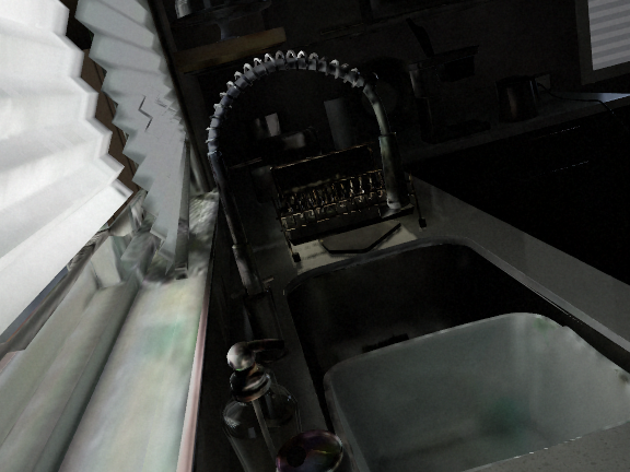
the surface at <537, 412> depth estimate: 88.5 cm
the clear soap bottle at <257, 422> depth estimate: 49.6 cm
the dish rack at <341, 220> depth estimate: 135.5 cm
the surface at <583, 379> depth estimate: 75.3 cm
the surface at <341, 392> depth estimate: 84.2 cm
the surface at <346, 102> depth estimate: 175.5 cm
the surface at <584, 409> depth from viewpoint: 75.8 cm
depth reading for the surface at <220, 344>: 83.3 cm
